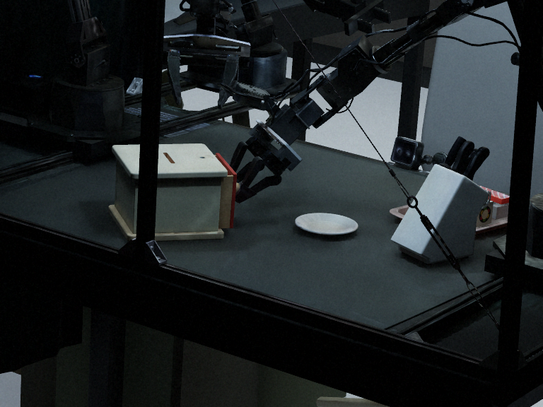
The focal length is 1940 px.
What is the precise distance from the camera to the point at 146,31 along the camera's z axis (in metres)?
2.716

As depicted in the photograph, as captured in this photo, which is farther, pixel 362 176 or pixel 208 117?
pixel 208 117

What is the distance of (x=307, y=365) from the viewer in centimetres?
270.6

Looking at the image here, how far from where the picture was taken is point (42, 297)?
372.2cm

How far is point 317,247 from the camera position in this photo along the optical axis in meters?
2.977

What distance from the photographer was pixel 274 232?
303.4 centimetres

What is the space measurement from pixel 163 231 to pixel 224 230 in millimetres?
115

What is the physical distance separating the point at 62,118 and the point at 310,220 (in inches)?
20.79

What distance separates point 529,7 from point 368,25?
123.3 cm

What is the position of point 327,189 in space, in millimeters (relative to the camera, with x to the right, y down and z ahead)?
(94, -24, 3268)

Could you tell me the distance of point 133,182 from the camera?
2931 mm

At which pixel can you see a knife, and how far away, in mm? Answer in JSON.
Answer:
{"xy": [461, 155], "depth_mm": 2951}

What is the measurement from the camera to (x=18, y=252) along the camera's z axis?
294.1 centimetres

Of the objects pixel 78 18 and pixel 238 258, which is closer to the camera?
pixel 238 258

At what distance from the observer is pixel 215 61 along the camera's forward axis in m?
3.181

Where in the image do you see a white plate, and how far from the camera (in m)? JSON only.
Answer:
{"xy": [350, 225], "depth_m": 3.063}

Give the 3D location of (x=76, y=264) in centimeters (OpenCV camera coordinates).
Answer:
(-29.0, 9.1, 287.8)

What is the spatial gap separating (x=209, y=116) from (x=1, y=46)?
1.364 feet

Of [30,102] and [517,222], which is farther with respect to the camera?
[30,102]
